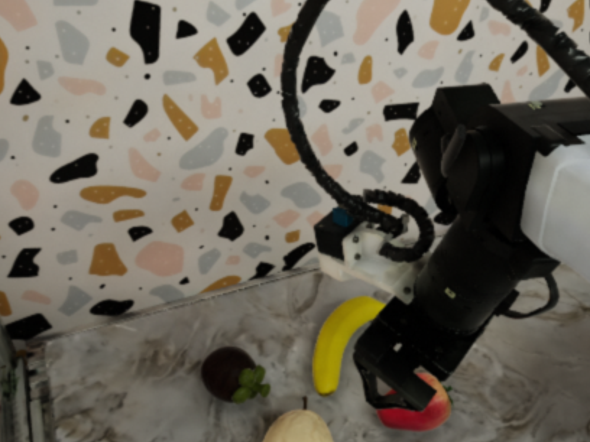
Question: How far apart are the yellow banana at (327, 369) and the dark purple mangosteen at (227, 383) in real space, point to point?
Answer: In the real scene, the yellow banana at (327, 369) and the dark purple mangosteen at (227, 383) are separated by 110 mm, point to point.

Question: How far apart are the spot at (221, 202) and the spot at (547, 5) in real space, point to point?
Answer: In the real scene, the spot at (221, 202) and the spot at (547, 5) are separated by 487 mm, point to point.

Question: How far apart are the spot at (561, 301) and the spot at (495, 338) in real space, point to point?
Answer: In the real scene, the spot at (561, 301) and the spot at (495, 338) are separated by 125 mm, point to point.

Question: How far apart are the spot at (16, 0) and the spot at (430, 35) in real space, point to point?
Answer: In the real scene, the spot at (16, 0) and the spot at (430, 35) are separated by 437 mm, point to point.

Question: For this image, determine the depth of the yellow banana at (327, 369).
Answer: The yellow banana at (327, 369) lies at roughly 652 mm from the camera.

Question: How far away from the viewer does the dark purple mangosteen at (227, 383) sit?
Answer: The dark purple mangosteen at (227, 383) appears at a camera distance of 615 mm.

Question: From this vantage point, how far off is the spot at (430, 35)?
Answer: In camera coordinates, the spot at (430, 35) has a depth of 719 mm.

